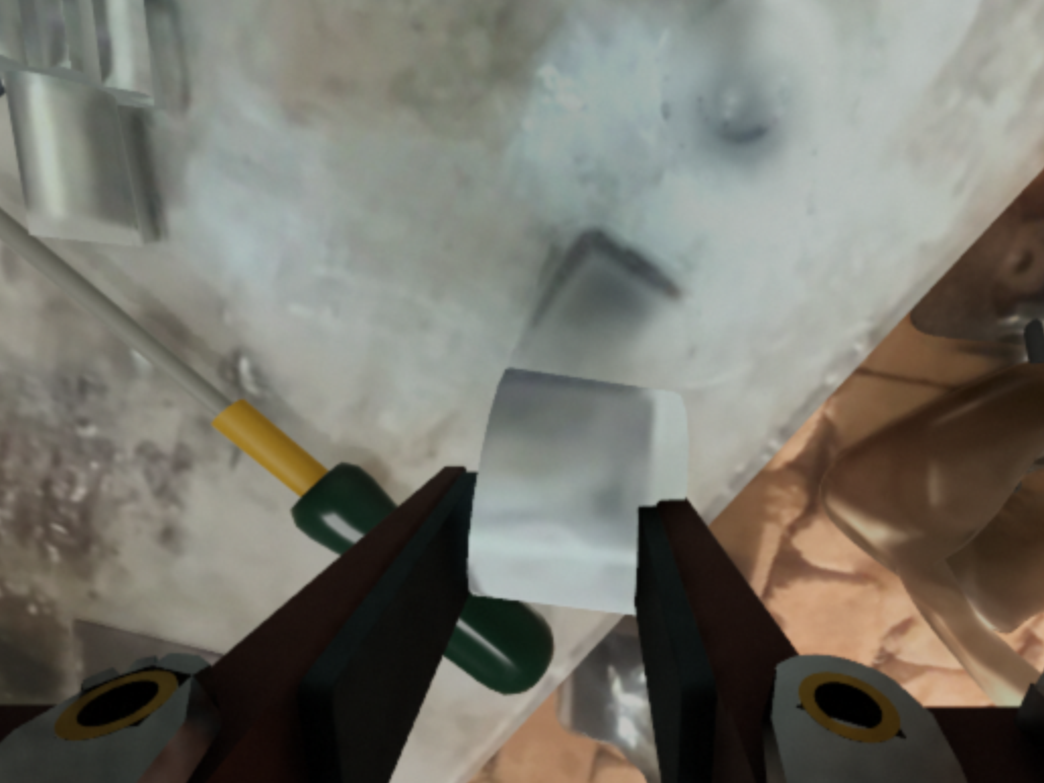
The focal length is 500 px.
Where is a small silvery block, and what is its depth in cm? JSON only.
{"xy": [570, 544], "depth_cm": 8.2}
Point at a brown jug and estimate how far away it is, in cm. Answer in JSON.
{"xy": [929, 493], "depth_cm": 42.6}
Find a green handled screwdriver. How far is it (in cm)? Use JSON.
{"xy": [355, 506], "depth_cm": 14.7}
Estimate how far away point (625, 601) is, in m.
0.089
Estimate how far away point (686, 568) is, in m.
0.060
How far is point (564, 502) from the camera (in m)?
0.081
